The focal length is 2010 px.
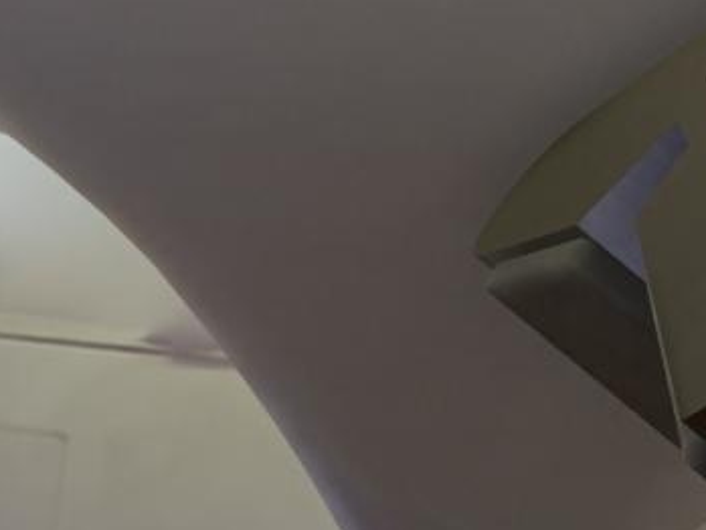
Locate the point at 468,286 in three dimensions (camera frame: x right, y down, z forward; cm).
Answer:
(1.2, 0.2, 20.6)

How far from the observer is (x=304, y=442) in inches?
9.39

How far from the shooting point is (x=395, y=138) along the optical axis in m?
0.190

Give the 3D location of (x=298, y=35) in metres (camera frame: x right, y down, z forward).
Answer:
(-0.005, -0.021, 0.184)

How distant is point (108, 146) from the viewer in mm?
202

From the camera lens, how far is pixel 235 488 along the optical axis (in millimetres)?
365

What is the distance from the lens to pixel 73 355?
38.6 centimetres

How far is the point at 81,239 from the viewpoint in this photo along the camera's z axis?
411 mm

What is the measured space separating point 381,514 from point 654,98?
0.095 m

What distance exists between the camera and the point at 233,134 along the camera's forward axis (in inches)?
7.70

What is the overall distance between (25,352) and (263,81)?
209 millimetres

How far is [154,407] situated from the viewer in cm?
37.4

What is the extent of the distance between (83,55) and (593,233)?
0.061 meters

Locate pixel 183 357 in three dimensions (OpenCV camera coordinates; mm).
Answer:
(-32, 17, 382)

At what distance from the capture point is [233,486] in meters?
0.365
